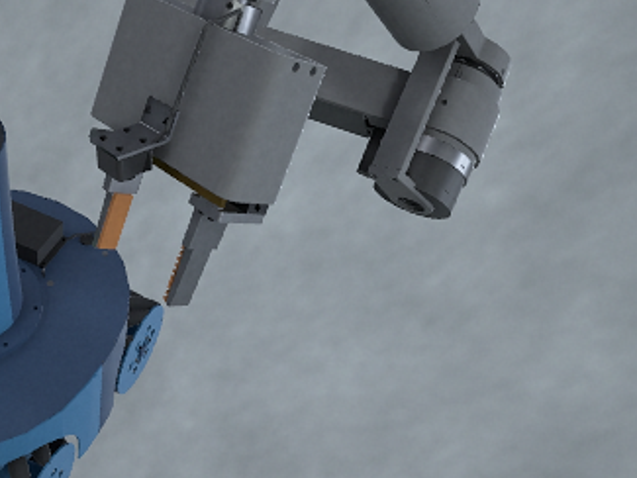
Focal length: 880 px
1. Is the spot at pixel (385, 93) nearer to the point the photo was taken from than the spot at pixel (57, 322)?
Yes.
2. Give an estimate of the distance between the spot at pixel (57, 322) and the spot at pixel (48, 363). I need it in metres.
0.08m.
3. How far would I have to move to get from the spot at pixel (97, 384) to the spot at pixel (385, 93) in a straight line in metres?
0.92m.
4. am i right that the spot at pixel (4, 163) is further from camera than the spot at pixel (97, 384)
No.
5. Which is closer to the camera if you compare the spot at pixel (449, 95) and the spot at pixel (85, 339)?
The spot at pixel (449, 95).
